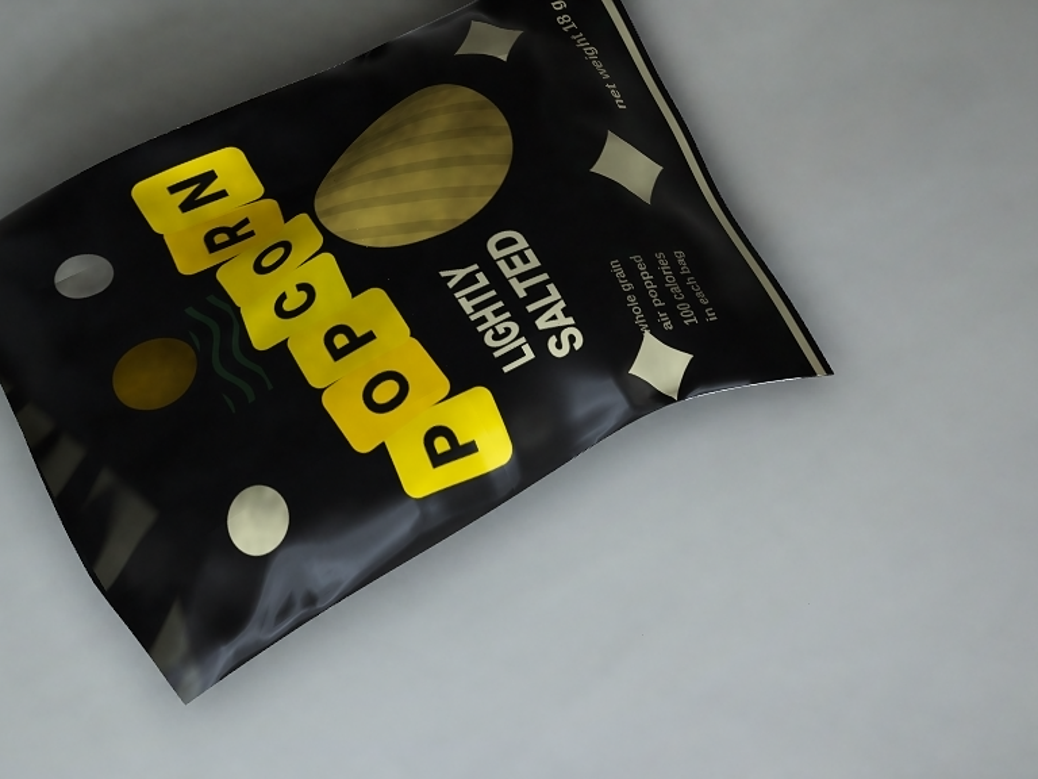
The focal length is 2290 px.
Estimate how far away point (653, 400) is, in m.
0.49
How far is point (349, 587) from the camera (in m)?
0.48
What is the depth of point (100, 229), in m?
0.50
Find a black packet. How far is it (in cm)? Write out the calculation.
Location: (533, 271)
Opposite edges: (44, 484), (698, 149)
Size in the image = sqrt((698 - 44)^2 + (484 - 149)^2) = 735 px
Real size: about 16.7 cm
Depth = focal length * real size / size in the image = 2290 * 16.7 / 735 = 52.0 cm
